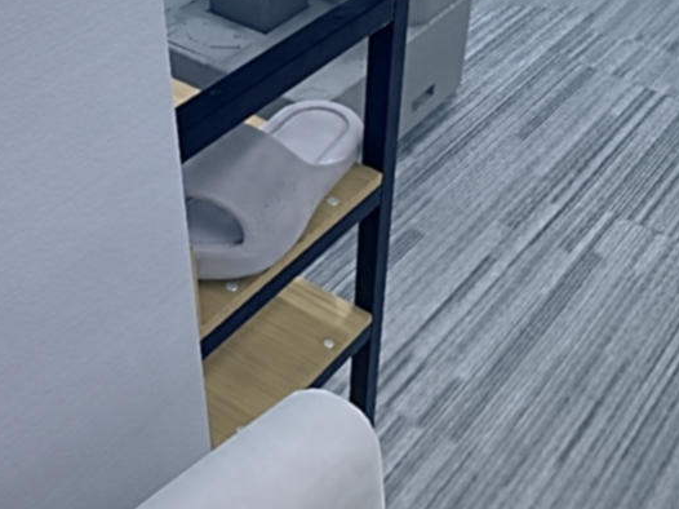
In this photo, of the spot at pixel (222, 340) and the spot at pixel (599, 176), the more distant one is the spot at pixel (599, 176).
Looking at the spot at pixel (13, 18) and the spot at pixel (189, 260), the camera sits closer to the spot at pixel (13, 18).
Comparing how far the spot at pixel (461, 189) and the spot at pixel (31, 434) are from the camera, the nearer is the spot at pixel (31, 434).
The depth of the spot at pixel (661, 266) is 152.2 cm.
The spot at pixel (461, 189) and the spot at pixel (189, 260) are 109.9 cm apart.
